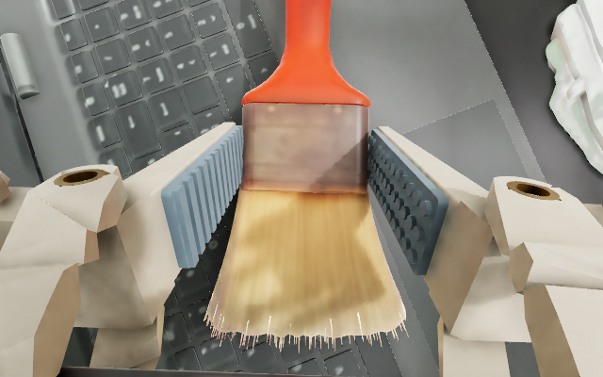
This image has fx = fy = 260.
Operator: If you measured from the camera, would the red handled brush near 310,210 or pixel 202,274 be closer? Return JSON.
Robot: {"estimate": "red handled brush near 310,210"}
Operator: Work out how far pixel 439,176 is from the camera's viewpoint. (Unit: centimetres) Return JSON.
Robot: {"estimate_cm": 5.4}
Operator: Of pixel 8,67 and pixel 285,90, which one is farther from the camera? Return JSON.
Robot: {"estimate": "pixel 8,67"}
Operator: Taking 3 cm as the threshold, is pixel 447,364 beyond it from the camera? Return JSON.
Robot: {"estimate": true}
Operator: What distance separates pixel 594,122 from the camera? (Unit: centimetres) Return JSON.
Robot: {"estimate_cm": 14.1}
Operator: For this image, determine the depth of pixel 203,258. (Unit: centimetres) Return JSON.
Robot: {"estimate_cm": 12.8}
